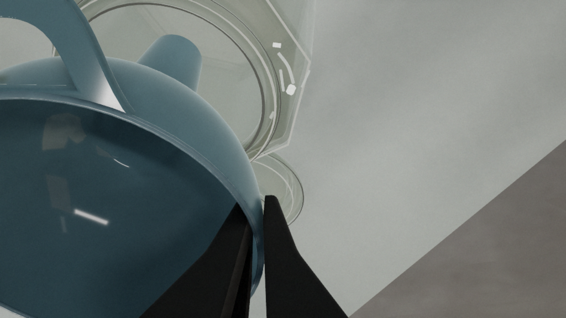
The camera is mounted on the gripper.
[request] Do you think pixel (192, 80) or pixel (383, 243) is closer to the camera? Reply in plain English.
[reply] Pixel (192, 80) is nearer.
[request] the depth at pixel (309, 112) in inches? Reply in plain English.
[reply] That's 13.9 inches.
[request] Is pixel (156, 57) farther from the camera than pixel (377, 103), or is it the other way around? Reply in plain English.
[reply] Pixel (377, 103) is more distant.
